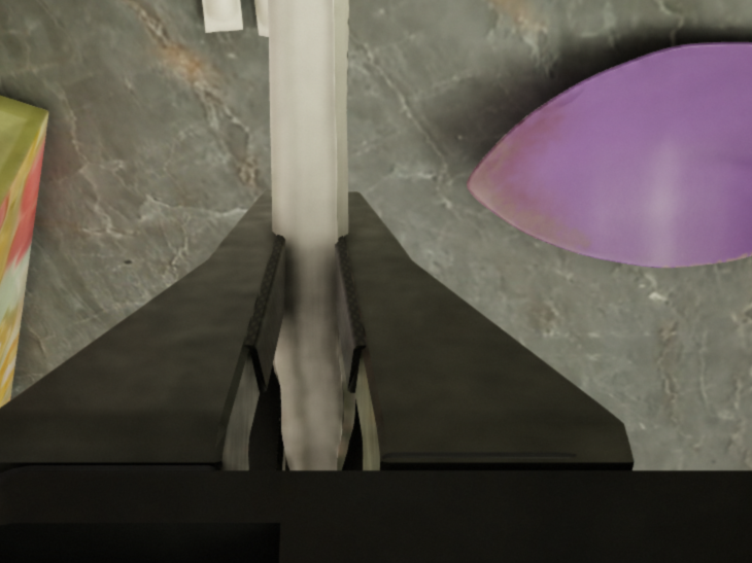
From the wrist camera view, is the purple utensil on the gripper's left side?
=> No.
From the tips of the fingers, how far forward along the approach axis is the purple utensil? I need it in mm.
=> The approach-axis offset between the TCP and the purple utensil is 132 mm.
